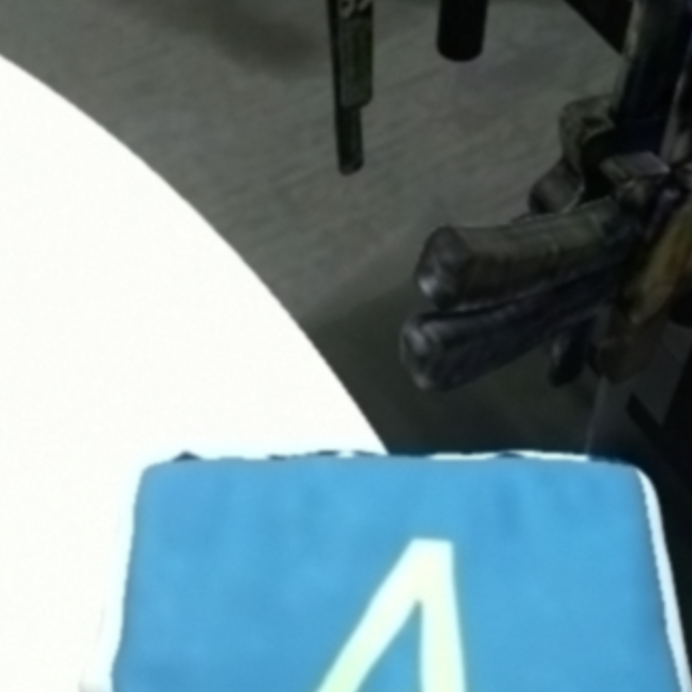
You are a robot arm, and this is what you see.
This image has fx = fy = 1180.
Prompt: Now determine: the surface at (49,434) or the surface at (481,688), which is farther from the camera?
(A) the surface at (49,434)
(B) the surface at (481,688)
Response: (A)

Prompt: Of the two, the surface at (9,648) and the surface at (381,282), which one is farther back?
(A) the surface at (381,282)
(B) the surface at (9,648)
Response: (A)

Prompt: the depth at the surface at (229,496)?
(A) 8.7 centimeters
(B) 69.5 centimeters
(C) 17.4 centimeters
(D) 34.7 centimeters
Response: (C)

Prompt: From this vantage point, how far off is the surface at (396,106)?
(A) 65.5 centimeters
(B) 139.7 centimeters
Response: (B)

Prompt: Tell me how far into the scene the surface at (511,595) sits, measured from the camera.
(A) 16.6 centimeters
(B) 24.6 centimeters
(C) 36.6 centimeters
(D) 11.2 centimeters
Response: (A)

